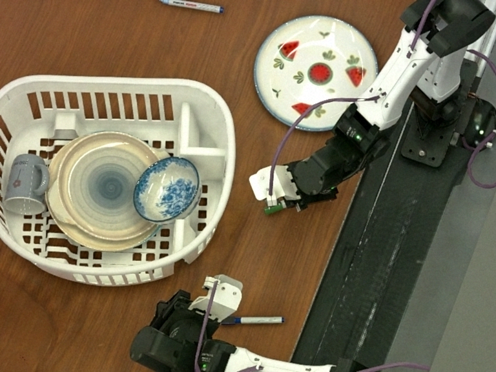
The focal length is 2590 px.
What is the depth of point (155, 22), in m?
4.40
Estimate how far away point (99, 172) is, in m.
4.26
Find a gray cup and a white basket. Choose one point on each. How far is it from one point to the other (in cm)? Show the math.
Gray cup: pixel (26, 201), depth: about 428.1 cm
White basket: pixel (208, 137), depth: about 431.5 cm
Offset across the image: about 31.6 cm
Depth offset = 431.5 - 428.1 = 3.4 cm
Total distance = sqrt(offset across the image^2 + depth offset^2) = sqrt(31.6^2 + 3.4^2) = 31.8 cm
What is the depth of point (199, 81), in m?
4.37
